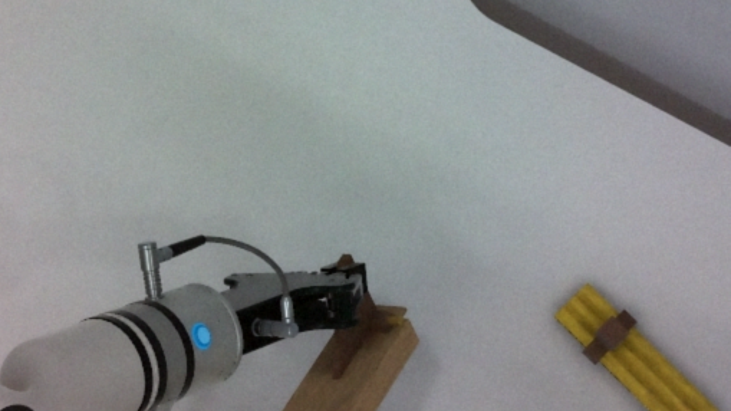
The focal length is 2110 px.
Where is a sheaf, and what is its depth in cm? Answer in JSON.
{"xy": [629, 362], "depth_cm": 137.1}
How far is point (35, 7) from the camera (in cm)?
146.1
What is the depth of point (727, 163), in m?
1.411
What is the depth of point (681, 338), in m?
1.384
